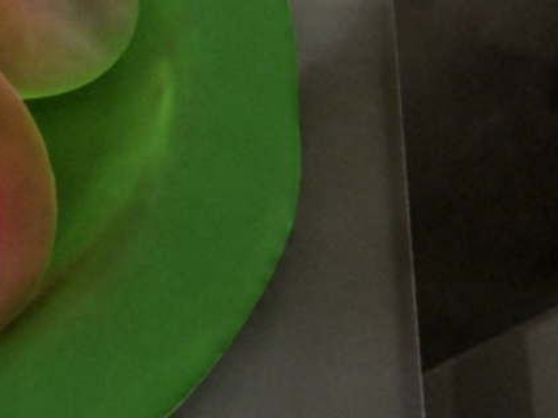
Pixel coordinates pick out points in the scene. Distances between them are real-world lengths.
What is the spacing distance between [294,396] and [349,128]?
0.075m

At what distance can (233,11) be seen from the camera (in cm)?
13.2

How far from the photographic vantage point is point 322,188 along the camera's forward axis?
15.6 cm

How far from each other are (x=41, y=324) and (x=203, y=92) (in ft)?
0.173

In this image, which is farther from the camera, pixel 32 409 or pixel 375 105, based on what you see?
pixel 375 105

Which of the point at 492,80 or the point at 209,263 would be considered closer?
the point at 209,263

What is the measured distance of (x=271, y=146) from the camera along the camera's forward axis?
0.116 meters

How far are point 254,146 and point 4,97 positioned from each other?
0.135 ft

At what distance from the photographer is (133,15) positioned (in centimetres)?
13.2

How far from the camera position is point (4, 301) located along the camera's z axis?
0.092 metres

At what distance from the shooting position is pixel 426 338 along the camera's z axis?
696mm

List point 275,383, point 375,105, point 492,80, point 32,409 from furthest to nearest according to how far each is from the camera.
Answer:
point 492,80 → point 375,105 → point 275,383 → point 32,409

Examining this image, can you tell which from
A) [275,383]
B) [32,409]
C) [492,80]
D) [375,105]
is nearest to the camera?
[32,409]

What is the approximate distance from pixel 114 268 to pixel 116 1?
5.5cm

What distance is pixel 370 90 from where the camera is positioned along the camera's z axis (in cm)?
17.7

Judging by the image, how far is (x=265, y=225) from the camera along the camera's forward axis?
108 millimetres

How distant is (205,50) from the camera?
0.128 meters

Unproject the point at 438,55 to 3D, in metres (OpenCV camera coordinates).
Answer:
(0.078, -0.075, 0.294)

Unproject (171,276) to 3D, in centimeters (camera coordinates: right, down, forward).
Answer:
(-1.7, 1.1, 10.1)

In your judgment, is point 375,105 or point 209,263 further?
point 375,105

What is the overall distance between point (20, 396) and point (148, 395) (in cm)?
1.7

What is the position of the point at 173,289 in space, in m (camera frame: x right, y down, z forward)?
(-0.017, 0.013, 0.100)

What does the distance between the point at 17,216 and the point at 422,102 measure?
0.865 feet
